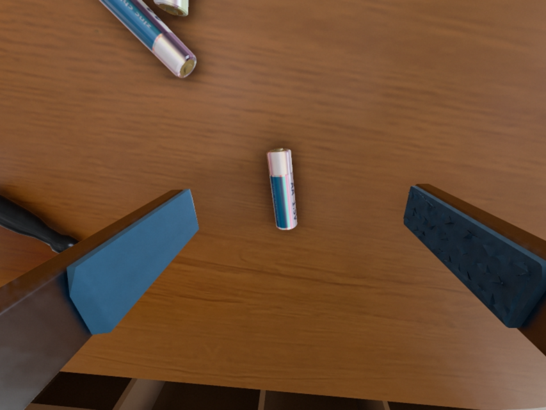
[request] Not the pixel distance, the real one: how far is the black handled screwdriver located at column 24, row 217 from the blue battery located at column 276, row 166?
(1) 306 millimeters
(2) 174 millimeters
[reply] 2
[request] ok so the black handled screwdriver located at column 24, row 217 and the blue battery located at column 276, row 166, which one is further away from the camera in this shot
(1) the black handled screwdriver
(2) the blue battery
[reply] 1
[request] which is nearer, the surface at column 220, row 389 or the surface at column 63, row 239
(1) the surface at column 63, row 239
(2) the surface at column 220, row 389
[reply] 1
